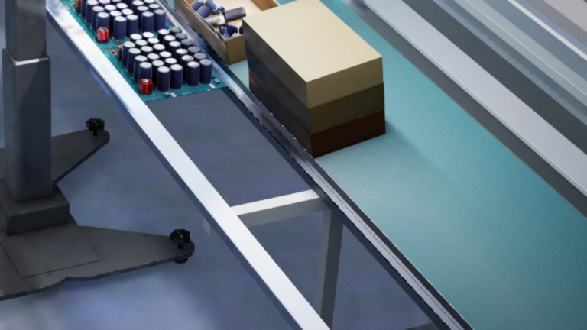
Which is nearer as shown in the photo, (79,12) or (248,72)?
(248,72)

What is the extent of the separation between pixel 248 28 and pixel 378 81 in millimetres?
396

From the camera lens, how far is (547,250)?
3788 millimetres

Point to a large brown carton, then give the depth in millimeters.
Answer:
[364, 126], 4175 millimeters

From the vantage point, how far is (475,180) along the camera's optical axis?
4.03m

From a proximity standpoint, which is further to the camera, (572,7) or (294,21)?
(294,21)

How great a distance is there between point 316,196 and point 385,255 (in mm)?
334

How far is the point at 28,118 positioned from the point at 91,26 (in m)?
0.37

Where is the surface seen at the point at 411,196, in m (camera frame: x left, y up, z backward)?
(-0.294, -0.079, -3.995)

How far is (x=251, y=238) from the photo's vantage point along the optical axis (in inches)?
151.40

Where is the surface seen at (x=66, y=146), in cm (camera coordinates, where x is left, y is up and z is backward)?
(77.4, 6.4, -546.8)

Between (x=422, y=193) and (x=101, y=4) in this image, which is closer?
(x=422, y=193)

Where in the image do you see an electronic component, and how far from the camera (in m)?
[175, 61], 4.452 m

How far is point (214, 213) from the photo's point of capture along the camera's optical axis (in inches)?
154.57

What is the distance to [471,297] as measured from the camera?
12.046ft

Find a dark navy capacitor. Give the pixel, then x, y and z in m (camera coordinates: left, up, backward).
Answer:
(146,16), at (0.428, 0.432, -4.671)

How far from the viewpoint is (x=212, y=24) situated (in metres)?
4.69

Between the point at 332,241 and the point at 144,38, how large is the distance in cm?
85.4

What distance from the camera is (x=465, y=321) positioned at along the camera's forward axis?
11.788 ft

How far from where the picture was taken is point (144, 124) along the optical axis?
167.76 inches
